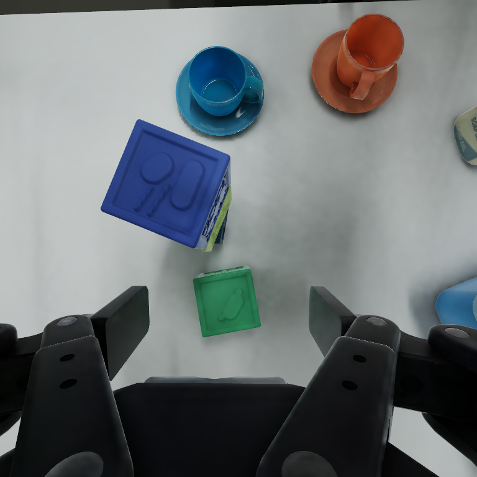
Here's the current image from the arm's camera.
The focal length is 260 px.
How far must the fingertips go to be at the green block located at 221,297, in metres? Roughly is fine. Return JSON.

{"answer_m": 0.11}

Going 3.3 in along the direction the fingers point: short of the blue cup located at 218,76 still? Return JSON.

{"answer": true}

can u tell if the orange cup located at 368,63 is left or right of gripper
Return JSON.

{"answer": "right"}

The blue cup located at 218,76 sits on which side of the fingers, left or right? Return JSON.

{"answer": "left"}

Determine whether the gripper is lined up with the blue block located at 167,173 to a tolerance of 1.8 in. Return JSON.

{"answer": false}

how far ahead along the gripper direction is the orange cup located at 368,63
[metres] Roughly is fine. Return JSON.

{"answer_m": 0.20}

